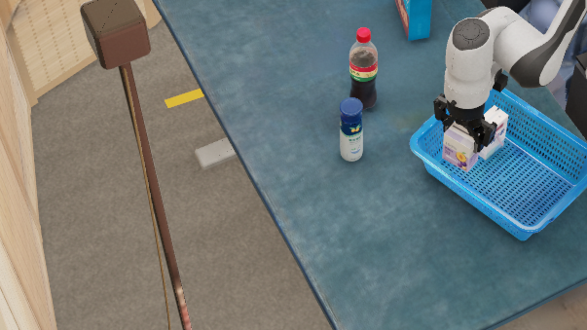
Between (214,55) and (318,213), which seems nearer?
(318,213)

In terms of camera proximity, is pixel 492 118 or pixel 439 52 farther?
pixel 439 52

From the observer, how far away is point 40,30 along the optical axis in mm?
3748

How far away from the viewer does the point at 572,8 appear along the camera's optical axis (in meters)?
2.280

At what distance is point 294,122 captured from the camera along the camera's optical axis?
2861mm

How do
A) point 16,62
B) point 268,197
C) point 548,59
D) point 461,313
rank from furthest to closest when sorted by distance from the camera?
1. point 16,62
2. point 268,197
3. point 461,313
4. point 548,59

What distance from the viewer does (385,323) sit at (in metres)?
2.551

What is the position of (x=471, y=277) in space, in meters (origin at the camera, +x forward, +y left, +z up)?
(2.605, -0.371, -0.235)

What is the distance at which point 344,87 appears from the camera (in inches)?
114.74

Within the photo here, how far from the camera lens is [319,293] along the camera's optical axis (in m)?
2.598

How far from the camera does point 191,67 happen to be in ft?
9.761

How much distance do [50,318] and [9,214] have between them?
459 millimetres

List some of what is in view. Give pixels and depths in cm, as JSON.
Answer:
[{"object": "blue snack box", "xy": [417, 20], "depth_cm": 293.5}, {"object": "soda bottle", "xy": [362, 75], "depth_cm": 276.0}, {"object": "blue basket", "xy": [419, 140], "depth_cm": 269.1}]

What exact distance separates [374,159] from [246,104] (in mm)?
333

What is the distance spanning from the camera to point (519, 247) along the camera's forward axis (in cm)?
264.2

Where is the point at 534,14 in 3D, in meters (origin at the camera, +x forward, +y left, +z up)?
(3.153, -0.609, 0.381)

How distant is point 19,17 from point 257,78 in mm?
1034

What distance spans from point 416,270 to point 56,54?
1.687 m
